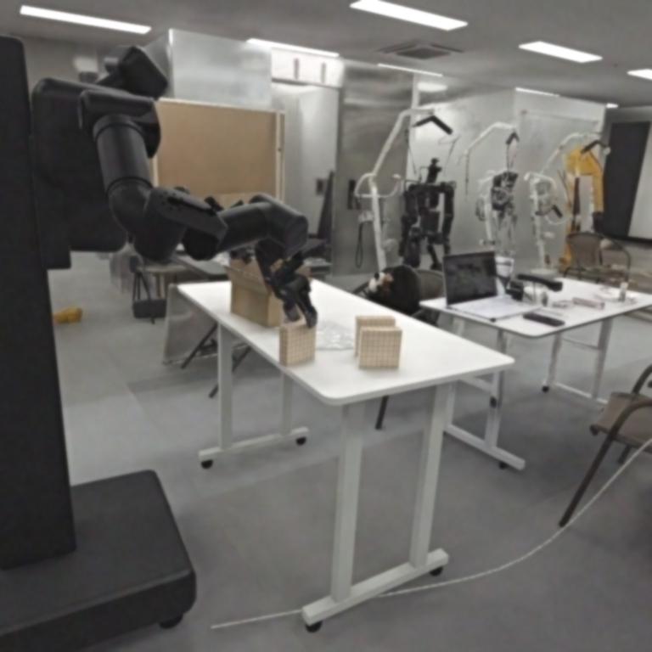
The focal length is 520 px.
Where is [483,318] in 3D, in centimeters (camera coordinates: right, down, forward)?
(66.6, -3.1, 219.3)

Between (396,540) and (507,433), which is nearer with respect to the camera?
(396,540)

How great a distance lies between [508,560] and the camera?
1.78 meters

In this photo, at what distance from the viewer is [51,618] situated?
1216 millimetres

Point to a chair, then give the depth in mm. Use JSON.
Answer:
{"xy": [635, 426], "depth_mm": 1866}

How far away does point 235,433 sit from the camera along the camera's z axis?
2554 millimetres

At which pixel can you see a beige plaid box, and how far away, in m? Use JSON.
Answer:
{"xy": [297, 345], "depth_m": 1.285}

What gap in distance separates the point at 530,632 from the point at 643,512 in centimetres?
88.4

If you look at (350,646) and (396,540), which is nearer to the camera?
(350,646)

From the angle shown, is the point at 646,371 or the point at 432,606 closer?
the point at 432,606

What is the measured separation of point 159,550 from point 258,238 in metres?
0.94

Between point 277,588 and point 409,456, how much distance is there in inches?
38.33

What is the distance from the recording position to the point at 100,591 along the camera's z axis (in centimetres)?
128.8

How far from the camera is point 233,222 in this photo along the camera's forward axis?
98.3 centimetres

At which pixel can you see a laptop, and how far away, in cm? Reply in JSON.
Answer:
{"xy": [476, 284], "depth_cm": 245.4}

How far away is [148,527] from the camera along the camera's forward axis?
1521 millimetres

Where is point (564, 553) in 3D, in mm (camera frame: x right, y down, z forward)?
(839, 797, 1822)

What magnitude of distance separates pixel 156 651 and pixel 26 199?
1204 mm

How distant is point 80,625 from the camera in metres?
1.24

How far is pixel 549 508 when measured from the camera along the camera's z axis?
206.5 cm
